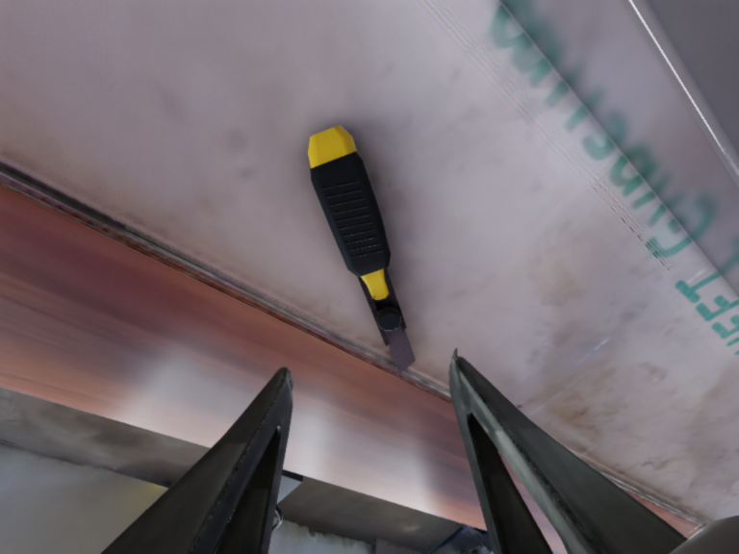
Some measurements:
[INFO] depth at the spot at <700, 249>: 0.20 metres
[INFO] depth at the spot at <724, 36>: 0.10 metres
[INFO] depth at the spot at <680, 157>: 0.14 metres
